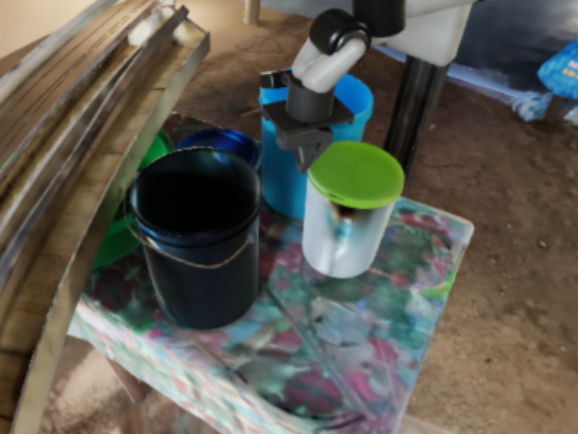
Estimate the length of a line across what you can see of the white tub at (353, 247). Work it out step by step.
Real size ≈ 11.8 cm
Edge pixels: (303, 222), (380, 243)
Apparent size = √((380 - 303)² + (243 - 222)²) = 80 px
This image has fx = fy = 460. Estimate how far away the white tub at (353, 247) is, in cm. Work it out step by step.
Depth = focal length · real size / apparent size = 460 · 11.8 / 80 = 67.8 cm
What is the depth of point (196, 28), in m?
0.914
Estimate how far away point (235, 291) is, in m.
0.592
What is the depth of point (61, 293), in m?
0.449
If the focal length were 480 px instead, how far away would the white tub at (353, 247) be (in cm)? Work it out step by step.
Depth = focal length · real size / apparent size = 480 · 11.8 / 80 = 70.8 cm
